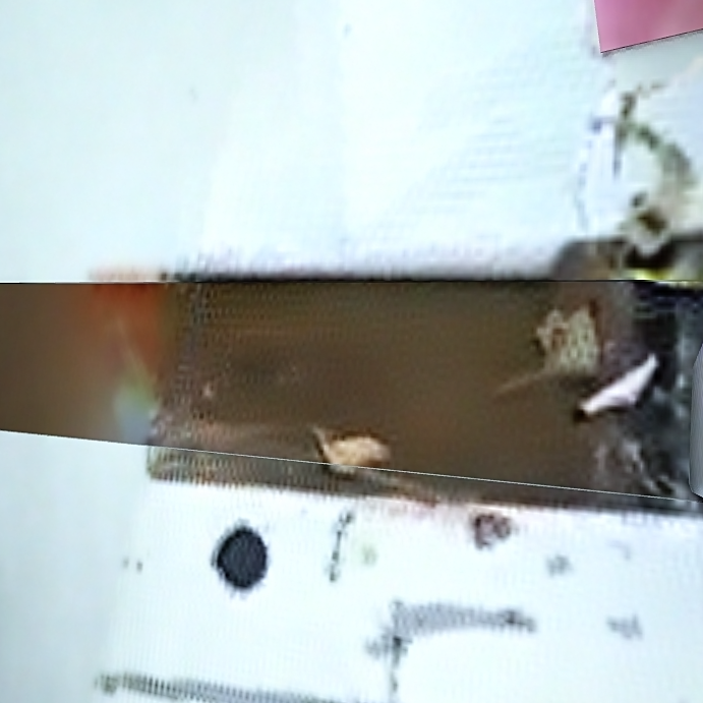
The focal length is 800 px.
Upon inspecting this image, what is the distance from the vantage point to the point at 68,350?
26.9cm

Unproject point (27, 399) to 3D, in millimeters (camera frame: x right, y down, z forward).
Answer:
(-111, 16, 272)

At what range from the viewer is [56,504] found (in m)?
0.260

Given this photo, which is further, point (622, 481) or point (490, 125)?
point (490, 125)

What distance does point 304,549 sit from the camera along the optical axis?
22.8cm

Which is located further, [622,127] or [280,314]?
[280,314]

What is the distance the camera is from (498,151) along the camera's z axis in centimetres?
22.5

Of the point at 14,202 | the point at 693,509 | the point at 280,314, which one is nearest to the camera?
the point at 693,509

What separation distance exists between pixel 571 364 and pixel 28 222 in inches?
7.58

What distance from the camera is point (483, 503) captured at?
0.213 meters

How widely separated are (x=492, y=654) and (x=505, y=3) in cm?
18.0

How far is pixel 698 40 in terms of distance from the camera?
211 millimetres

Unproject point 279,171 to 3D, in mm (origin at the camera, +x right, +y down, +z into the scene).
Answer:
(-23, -56, 249)

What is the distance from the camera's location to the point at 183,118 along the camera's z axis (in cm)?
26.5

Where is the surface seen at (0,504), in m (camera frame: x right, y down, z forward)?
(-0.119, 0.052, 0.268)

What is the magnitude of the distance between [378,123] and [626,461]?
120 mm

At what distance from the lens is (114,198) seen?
10.62 inches

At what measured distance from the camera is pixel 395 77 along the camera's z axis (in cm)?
24.0

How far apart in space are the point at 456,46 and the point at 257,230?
0.080m

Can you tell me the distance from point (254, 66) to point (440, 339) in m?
0.110

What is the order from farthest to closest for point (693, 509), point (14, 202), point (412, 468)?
point (14, 202) → point (412, 468) → point (693, 509)

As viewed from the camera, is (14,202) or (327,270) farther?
(14,202)

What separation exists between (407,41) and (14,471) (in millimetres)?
189
